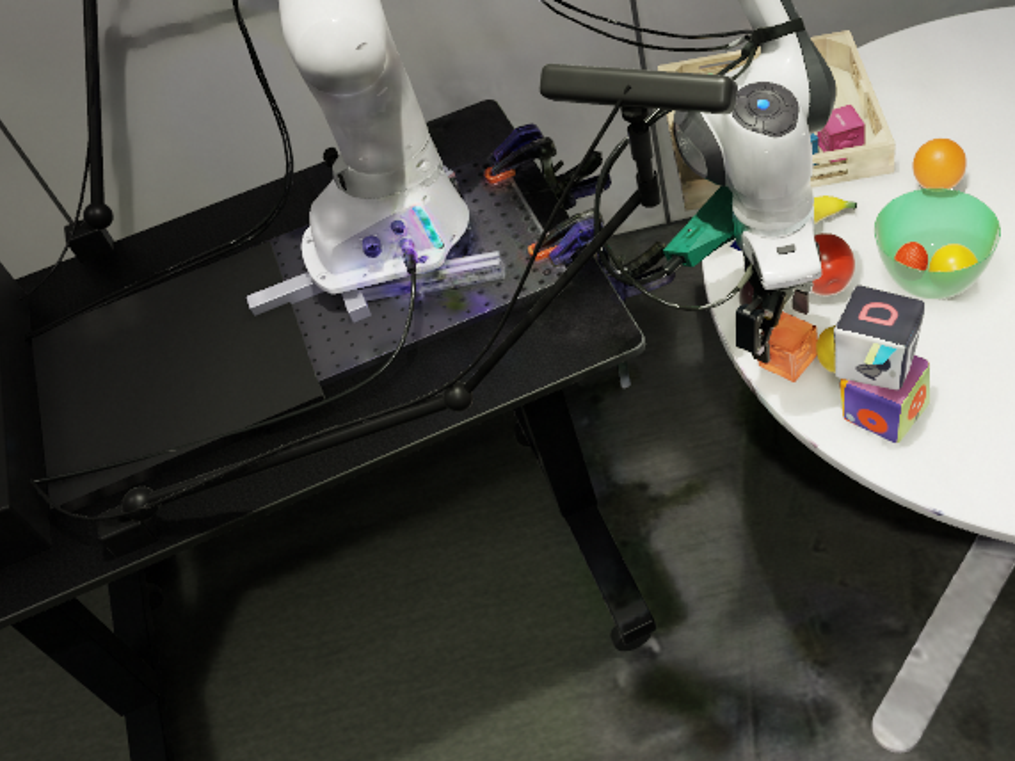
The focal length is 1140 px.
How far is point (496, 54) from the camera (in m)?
2.268
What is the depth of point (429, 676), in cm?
202.9
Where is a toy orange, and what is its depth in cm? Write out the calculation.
Location: (930, 159)
Edges: (912, 163), (966, 163)
Apparent span = 966 − 912 = 54 px
Physical span ≈ 7.1 cm
Depth = focal length × physical span / apparent span = 1140 × 7.1 / 54 = 149.9 cm
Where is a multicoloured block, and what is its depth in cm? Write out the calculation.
Location: (898, 411)
Edges: (844, 419), (929, 390)
Apparent span = √((929 − 844)² + (419 − 390)²) = 90 px
Physical span ≈ 10.2 cm
Depth = focal length × physical span / apparent span = 1140 × 10.2 / 90 = 129.2 cm
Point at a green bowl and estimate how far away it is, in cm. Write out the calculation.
Location: (976, 233)
Edges: (876, 243), (998, 243)
Apparent span = 998 − 876 = 122 px
Physical span ≈ 14.8 cm
Depth = focal length × physical span / apparent span = 1140 × 14.8 / 122 = 138.3 cm
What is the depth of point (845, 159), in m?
1.627
